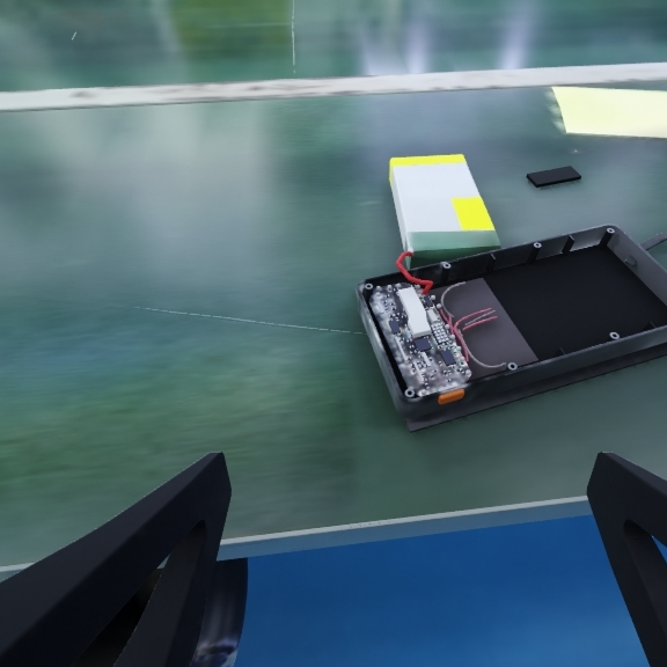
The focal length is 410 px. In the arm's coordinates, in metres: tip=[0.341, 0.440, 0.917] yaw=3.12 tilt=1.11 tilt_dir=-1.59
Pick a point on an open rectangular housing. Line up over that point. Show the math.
Open rectangular housing: pixel (585, 309)
Where the gripper would land: (379, 620)
Gap right in the image ≈ 0.110 m
Gap up in the image ≈ 0.116 m
Image right, in the arm's axes = (cos(yaw), sin(yaw)) = (cos(3.12), sin(3.12)) = (-1.000, 0.022)
Image up, in the arm's axes = (-sin(yaw), cos(yaw)) = (-0.022, -1.000)
Move = gap right × image right + gap up × image up = 0.110 × (-1.000, 0.022) + 0.116 × (-0.022, -1.000) = (-0.113, -0.114) m
Target = tip + move = (0.341, 0.440) + (-0.113, -0.114) = (0.228, 0.326) m
Length of the move = √((-0.113)² + (-0.114)²) = 0.161 m
Lined up before the move (within 0.02 m)? 0.161 ≥ 0.02, so no
